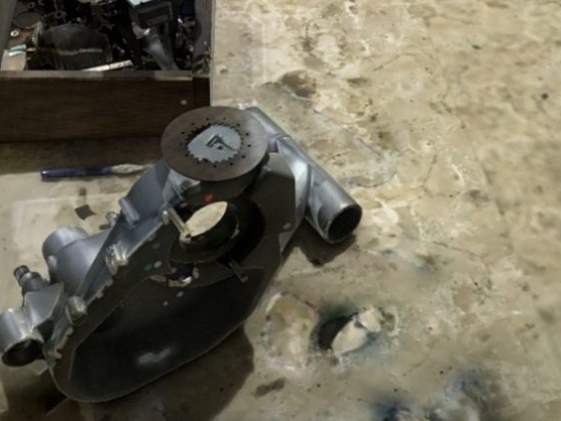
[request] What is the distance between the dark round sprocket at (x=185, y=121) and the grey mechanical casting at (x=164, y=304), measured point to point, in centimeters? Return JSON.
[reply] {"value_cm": 21}
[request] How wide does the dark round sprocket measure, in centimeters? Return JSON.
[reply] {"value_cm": 10}
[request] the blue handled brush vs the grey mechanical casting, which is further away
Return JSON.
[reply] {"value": "blue handled brush"}
